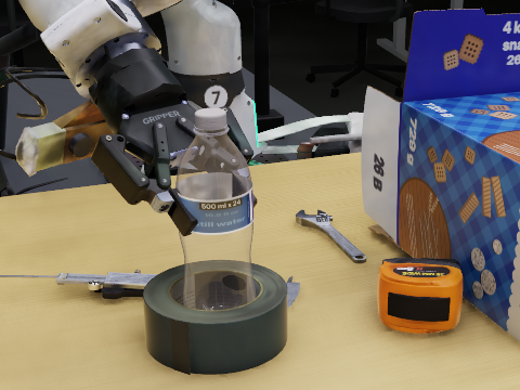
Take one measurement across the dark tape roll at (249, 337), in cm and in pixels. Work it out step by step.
True size ≈ 12.4 cm
Opposite edges: (144, 320), (288, 318)
Size in pixels = √((288 − 144)² + (320 − 318)²) = 144 px
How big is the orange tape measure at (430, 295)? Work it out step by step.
True size ≈ 7.9 cm
Opposite edges: (377, 295), (462, 295)
Size in pixels = 462 − 377 = 85 px
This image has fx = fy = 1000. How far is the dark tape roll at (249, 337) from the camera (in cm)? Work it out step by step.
Depth = focal length × true size ÷ size in pixels = 1000 × 12.4 ÷ 144 = 86.1 cm
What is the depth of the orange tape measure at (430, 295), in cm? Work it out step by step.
Depth = focal length × true size ÷ size in pixels = 1000 × 7.9 ÷ 85 = 92.9 cm
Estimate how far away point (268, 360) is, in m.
0.866
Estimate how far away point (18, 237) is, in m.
1.112
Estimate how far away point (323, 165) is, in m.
1.361
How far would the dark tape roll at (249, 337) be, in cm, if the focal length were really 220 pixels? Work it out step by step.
Depth = focal length × true size ÷ size in pixels = 220 × 12.4 ÷ 144 = 18.9 cm
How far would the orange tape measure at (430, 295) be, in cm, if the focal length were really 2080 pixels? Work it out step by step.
Depth = focal length × true size ÷ size in pixels = 2080 × 7.9 ÷ 85 = 193.3 cm
